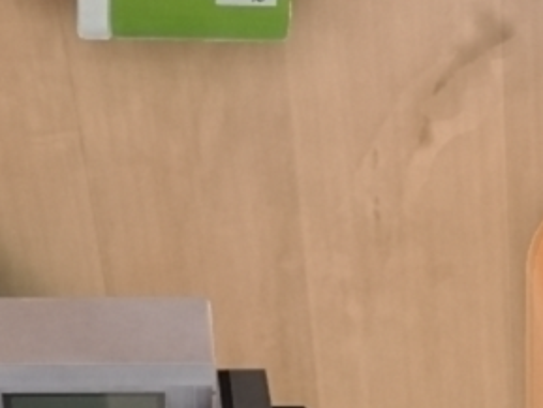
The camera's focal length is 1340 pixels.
Along the camera's viewing axis, the white digital timer seen at x=83, y=376 is 17.1 cm out.
A straight line from the spot at pixel x=224, y=296 to the white digital timer seen at x=83, y=376 would be 14.5 cm long.
The distance from the camera to the spot at pixel x=224, y=296 is 31.5 cm.
The segment joining the spot at pixel x=72, y=168 and the spot at pixel x=386, y=47 has a length of 7.5 cm.
The spot at pixel x=386, y=47 has a depth from the camera of 29.2 cm.
Between the spot at pixel x=72, y=168 and the spot at pixel x=31, y=390, the lens is nearest to the spot at pixel x=31, y=390.
